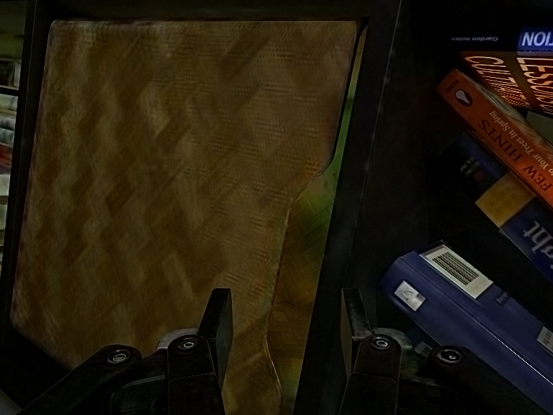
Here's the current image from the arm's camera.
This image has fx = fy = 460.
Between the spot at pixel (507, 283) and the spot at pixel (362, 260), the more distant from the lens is the spot at pixel (507, 283).
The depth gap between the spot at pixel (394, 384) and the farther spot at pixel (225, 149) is 18.8 centimetres.
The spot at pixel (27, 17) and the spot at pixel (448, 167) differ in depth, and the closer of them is the spot at pixel (448, 167).
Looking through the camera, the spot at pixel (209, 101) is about 30.7 centimetres away.
